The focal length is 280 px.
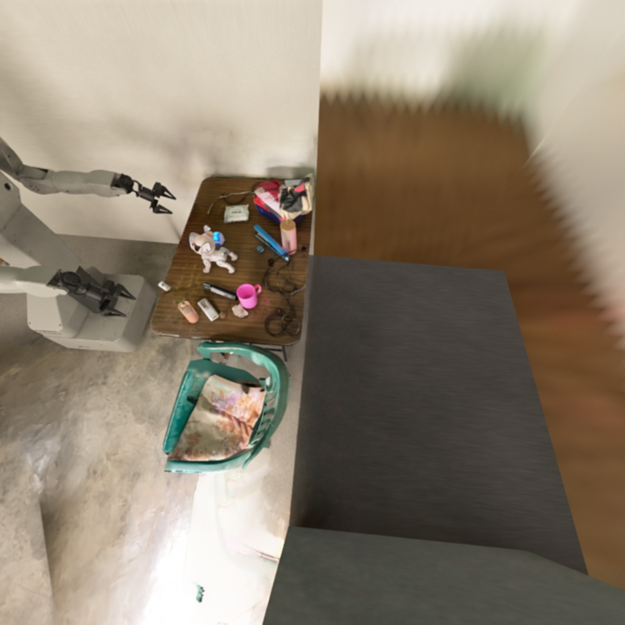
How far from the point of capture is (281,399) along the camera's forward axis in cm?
103.2

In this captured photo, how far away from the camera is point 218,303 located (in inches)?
54.12

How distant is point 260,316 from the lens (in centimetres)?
134.6

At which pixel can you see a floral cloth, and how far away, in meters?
[226,406], 1.334 meters

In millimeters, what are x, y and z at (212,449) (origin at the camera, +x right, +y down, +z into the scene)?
(-429, 590, 1223)

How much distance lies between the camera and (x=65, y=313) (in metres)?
1.693

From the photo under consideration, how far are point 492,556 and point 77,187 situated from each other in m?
2.604

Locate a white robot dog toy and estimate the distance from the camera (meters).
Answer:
(209, 255), 1.385 meters

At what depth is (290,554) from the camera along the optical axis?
1083 mm

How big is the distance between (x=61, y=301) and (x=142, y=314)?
1.403 ft

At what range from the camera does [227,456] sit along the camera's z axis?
1.214 metres

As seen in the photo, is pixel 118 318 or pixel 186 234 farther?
pixel 118 318

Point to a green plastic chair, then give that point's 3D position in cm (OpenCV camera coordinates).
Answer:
[193, 377], at (-57.7, 31.4, 137.4)

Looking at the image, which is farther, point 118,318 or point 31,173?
point 118,318

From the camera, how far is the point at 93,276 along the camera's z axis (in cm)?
187.3

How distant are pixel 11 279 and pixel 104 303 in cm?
29.7

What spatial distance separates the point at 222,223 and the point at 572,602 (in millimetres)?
2074

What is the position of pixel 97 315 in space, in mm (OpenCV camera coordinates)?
(-1390, 22, 1842)

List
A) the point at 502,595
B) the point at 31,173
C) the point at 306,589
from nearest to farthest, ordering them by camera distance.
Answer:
1. the point at 306,589
2. the point at 502,595
3. the point at 31,173

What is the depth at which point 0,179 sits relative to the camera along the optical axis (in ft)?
3.606
